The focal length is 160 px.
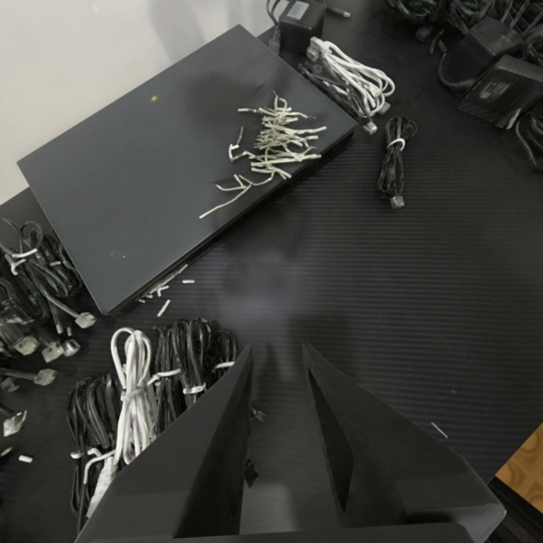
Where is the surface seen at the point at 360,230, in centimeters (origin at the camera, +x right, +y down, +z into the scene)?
(10.8, -5.0, 19.1)

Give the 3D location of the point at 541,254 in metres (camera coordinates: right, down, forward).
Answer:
(0.305, -0.020, 0.179)

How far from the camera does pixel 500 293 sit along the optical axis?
172 mm

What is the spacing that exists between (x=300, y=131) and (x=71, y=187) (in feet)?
0.92

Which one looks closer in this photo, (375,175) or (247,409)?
(247,409)

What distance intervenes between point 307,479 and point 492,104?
0.48 metres

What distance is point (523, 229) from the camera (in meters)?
0.18

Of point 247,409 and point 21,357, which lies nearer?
point 247,409

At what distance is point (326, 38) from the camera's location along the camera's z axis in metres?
0.25

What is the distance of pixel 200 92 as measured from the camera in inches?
8.30

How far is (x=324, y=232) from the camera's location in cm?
19.2

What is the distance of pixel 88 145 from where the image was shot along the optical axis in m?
0.20

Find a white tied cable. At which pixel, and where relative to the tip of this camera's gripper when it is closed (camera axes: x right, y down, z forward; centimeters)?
(136, 414), offset (-11.1, 5.9, 1.7)

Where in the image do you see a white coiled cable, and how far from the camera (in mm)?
[319, 44], 201 mm

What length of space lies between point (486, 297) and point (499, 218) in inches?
3.90

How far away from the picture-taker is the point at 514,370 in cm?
15.9

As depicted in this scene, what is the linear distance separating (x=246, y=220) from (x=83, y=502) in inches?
11.13

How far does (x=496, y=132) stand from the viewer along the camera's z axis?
0.21 metres
